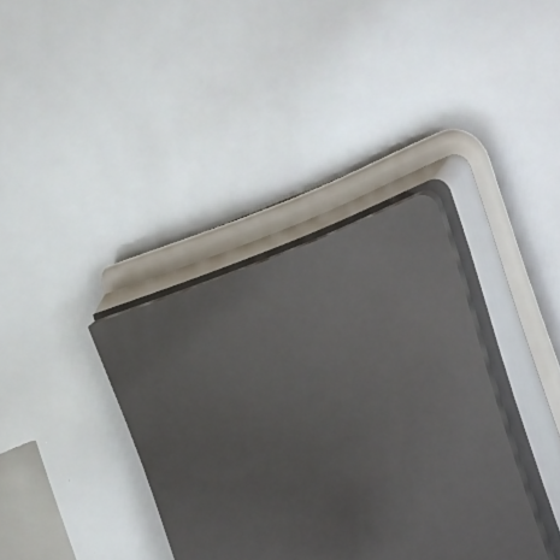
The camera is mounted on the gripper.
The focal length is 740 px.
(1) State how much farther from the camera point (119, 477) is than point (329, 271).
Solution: 4 cm
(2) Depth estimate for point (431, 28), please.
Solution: 18 cm
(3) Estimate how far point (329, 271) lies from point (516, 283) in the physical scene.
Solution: 4 cm
